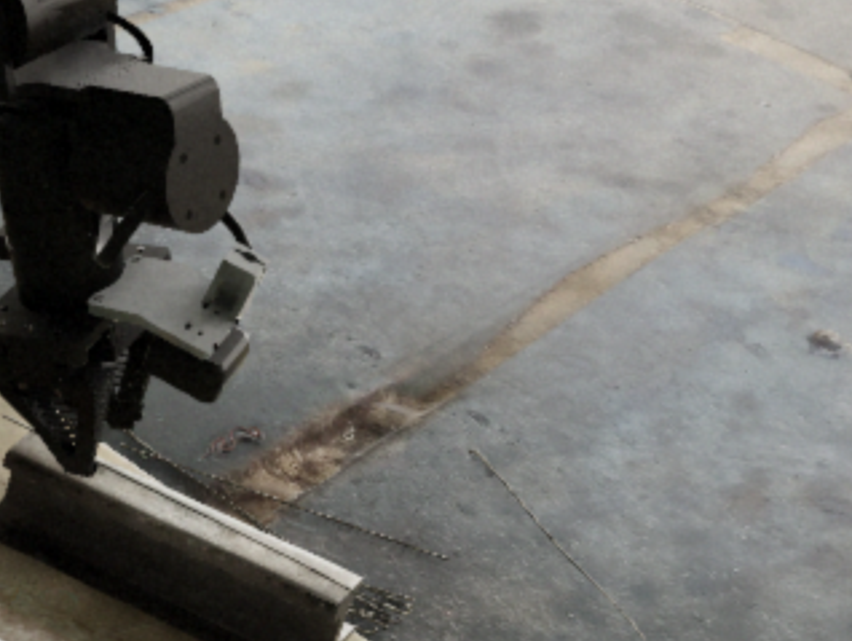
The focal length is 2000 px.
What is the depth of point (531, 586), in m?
1.461
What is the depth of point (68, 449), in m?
1.046
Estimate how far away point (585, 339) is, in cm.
174.3
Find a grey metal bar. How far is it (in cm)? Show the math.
Pixel: (266, 602)
Edge pixels: (9, 477), (346, 640)
Apparent size = sqrt((346 - 9)**2 + (640 - 477)**2) = 374 px
True size ~ 24.0 cm
Distance from the camera = focal length * true size / apparent size = 2000 * 24.0 / 374 = 128.3 cm
